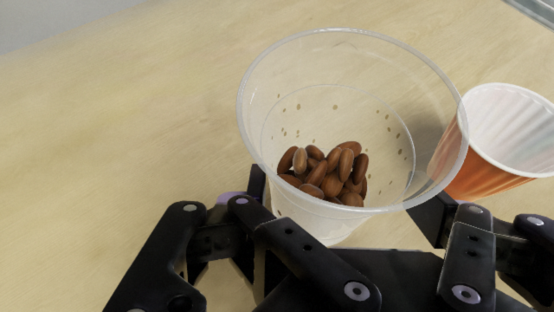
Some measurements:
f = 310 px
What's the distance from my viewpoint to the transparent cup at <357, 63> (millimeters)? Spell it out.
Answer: One hundred seventy-one millimetres.
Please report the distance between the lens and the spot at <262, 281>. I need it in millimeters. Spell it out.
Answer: One hundred millimetres.
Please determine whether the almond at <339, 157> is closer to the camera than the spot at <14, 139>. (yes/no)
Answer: Yes.
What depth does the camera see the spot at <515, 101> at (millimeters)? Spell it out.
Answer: Three hundred six millimetres.
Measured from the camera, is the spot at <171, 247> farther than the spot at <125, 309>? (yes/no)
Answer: Yes.
